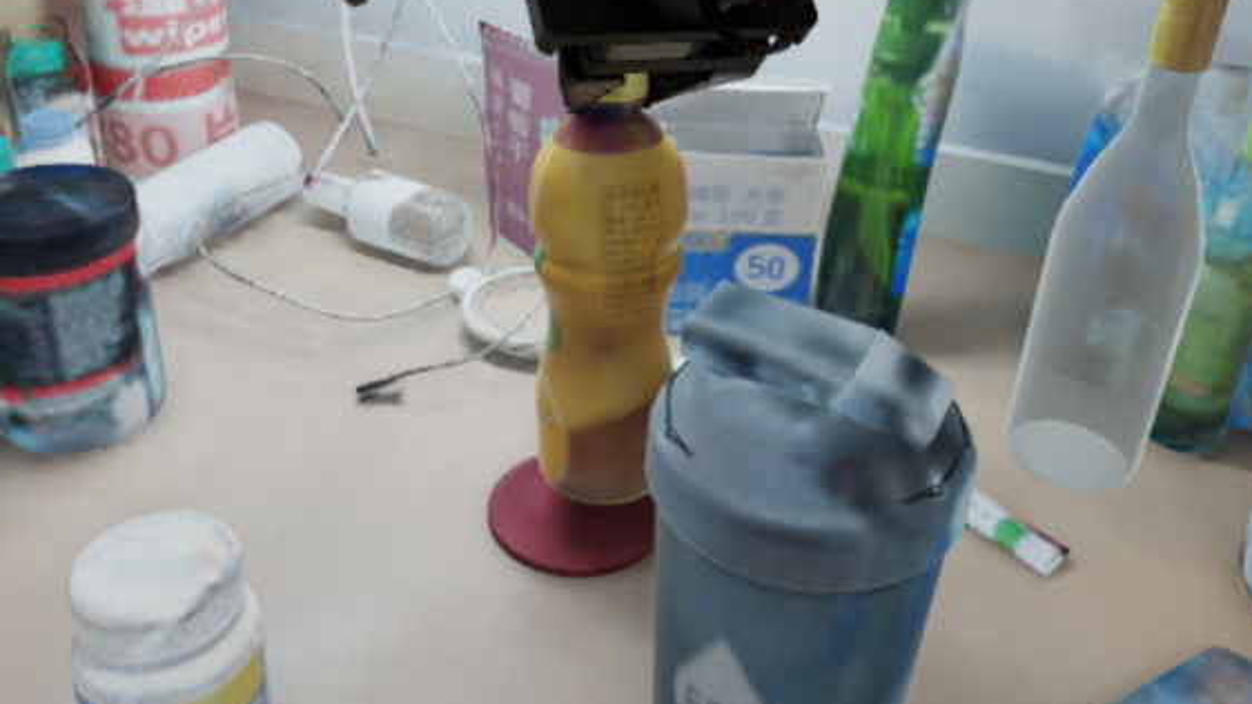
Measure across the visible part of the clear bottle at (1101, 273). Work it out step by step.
Physical size ≈ 7.2 cm
Opposite edges: (1045, 259), (1191, 296)
Apparent size = √((1191 - 1045)² + (296 - 259)²) = 151 px
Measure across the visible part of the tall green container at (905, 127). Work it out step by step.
Physical size ≈ 5.5 cm
Opposite edges: (853, 114), (939, 136)
Apparent size = √((939 - 853)² + (136 - 114)²) = 89 px
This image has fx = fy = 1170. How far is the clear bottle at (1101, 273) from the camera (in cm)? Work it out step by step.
Distance = focal length × physical size / apparent size = 1170 × 7.2 / 151 = 55.8 cm
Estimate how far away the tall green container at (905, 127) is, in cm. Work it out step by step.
Distance = focal length × physical size / apparent size = 1170 × 5.5 / 89 = 72.3 cm
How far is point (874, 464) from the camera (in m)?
0.305
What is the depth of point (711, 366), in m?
0.330
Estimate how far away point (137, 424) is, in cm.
59.9
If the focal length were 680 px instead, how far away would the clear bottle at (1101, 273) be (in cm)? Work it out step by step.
Distance = focal length × physical size / apparent size = 680 × 7.2 / 151 = 32.4 cm
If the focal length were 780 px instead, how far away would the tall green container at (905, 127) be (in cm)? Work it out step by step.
Distance = focal length × physical size / apparent size = 780 × 5.5 / 89 = 48.2 cm
